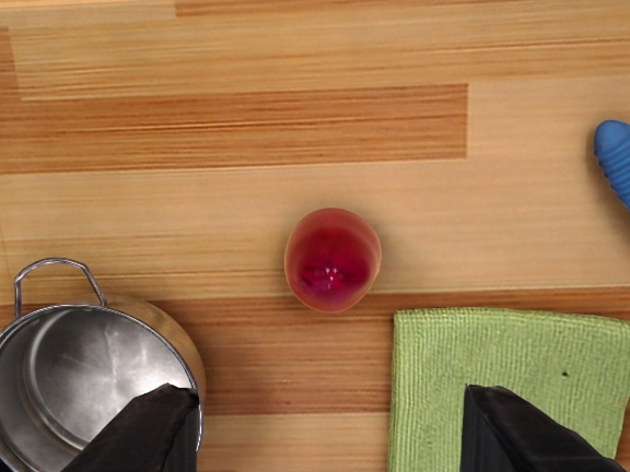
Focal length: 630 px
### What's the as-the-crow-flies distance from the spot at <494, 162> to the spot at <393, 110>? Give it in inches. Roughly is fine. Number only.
2

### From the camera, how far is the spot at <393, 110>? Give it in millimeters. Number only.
261

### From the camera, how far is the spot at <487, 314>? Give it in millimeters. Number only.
276

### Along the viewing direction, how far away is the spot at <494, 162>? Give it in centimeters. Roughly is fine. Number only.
27

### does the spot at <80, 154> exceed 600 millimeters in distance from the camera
No

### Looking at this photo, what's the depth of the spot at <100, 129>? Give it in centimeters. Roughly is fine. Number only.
27

